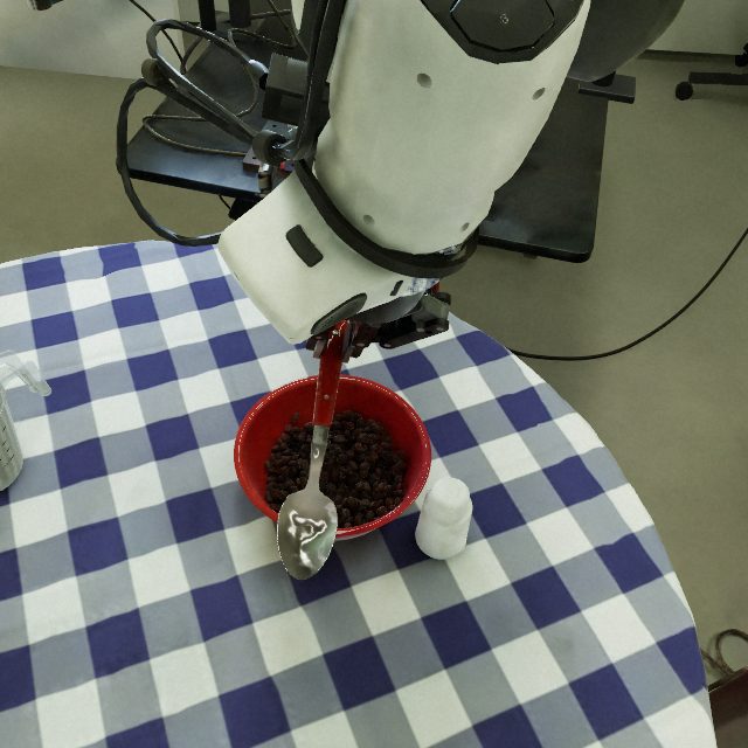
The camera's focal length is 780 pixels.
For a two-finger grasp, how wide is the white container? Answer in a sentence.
Edge to edge, the white container spans 40 millimeters.
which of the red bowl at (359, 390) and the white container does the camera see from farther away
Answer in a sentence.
Comparing how far the red bowl at (359, 390) and the white container are from the camera, the farther is the red bowl.
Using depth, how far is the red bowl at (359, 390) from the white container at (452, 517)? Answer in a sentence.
A string stretched from the red bowl at (359, 390) to the white container at (452, 517) would measure 153 millimeters.
